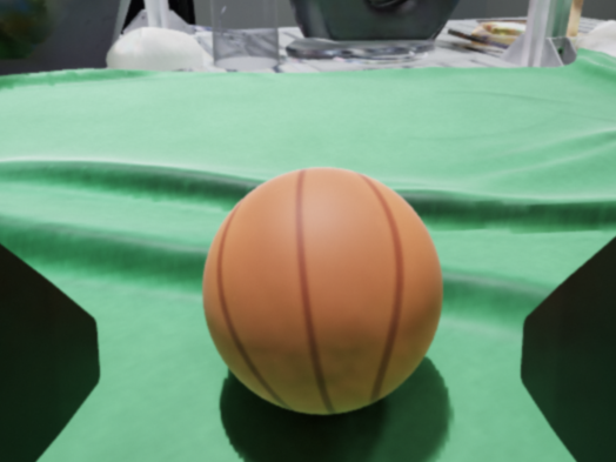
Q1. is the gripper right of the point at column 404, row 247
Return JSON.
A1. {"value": false}

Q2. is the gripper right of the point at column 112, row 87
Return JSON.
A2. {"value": true}

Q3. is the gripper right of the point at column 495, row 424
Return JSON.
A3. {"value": false}

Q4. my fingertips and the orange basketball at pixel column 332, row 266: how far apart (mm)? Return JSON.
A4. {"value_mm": 18}

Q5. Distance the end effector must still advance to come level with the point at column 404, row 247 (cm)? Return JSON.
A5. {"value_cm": 2.3}

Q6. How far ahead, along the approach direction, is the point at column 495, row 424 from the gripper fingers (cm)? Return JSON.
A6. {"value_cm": 3.3}

